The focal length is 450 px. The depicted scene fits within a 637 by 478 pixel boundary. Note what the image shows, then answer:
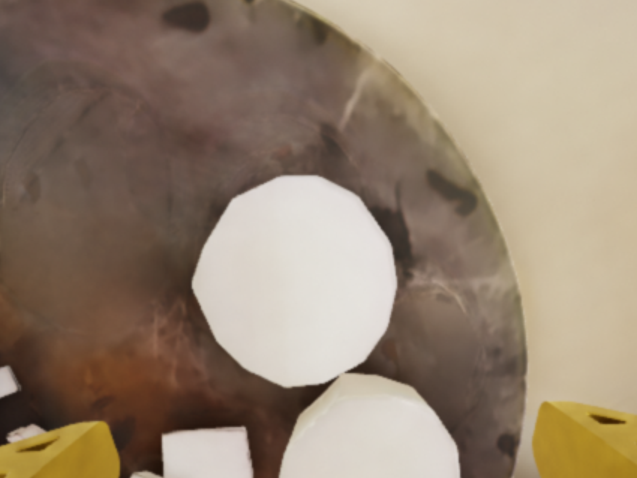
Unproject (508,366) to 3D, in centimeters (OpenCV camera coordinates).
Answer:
(7.6, 5.2, 17.2)

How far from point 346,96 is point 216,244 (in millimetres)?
81

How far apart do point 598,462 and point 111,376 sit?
164 millimetres

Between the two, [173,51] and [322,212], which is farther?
[173,51]

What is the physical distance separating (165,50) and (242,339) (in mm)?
115

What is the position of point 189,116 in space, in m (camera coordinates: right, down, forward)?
(-0.048, -0.044, 0.181)

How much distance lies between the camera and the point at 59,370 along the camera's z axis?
0.565ft

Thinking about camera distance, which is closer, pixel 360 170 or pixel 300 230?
pixel 300 230

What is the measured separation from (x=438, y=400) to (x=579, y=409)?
0.320 ft

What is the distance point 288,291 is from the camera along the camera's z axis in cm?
13.8

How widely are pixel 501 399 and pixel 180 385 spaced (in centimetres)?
12.7

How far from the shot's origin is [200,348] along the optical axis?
0.568 ft

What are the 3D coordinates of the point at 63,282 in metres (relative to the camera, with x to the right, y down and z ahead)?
(-0.097, 0.019, 0.175)

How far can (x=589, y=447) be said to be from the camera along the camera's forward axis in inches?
2.75

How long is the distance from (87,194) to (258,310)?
3.49 inches

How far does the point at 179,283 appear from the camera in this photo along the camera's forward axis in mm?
175

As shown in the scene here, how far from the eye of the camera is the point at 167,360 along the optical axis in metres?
0.173

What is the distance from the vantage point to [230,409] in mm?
171

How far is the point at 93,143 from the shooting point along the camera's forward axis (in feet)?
0.590

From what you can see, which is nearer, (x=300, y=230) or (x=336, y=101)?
(x=300, y=230)

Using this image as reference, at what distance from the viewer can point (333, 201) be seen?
0.139 m
